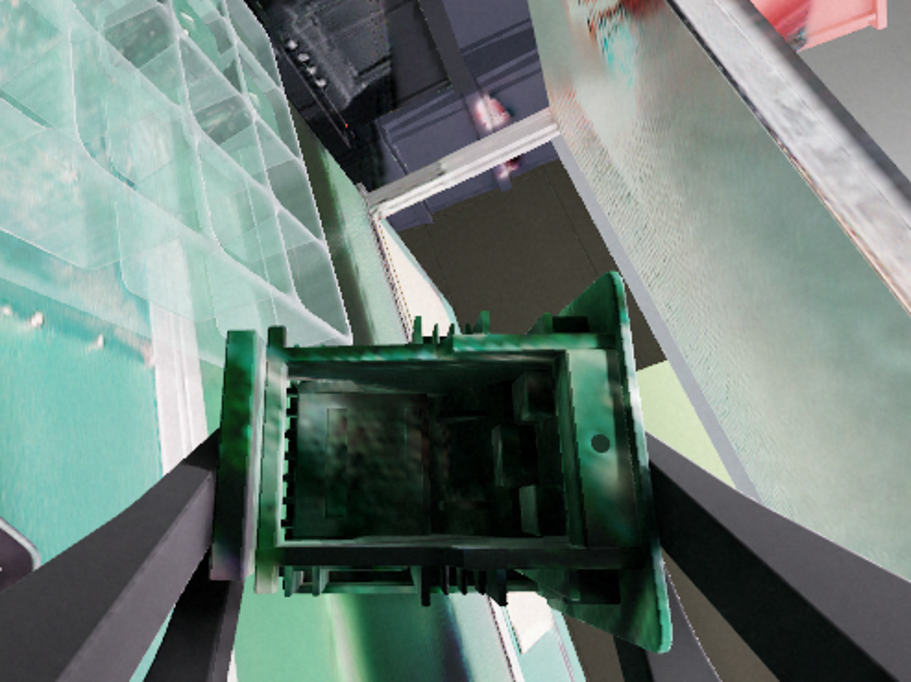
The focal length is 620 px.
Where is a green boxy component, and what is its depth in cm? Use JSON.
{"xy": [372, 438], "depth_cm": 11.8}
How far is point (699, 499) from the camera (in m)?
0.070
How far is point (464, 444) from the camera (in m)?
0.115
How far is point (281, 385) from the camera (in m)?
0.093
